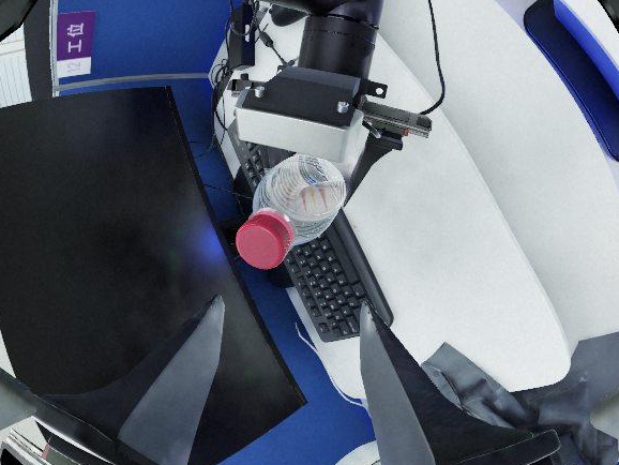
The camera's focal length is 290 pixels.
The camera's distance to point x=468, y=421 comes out to 4.9 centimetres.
The z-distance from the camera to point x=44, y=137 is 28.6 centimetres.
As for point x=365, y=125 and point x=86, y=138, the farther away is point x=86, y=138.
When point x=118, y=298 and point x=608, y=145 are compared by distance to the camera, the closer is point x=118, y=298.
The real-world distance between point x=118, y=298 and point x=468, y=421 is approximately 37.5 centimetres.
Seen from the camera, point x=193, y=80 lies at a depth of 68.7 centimetres.
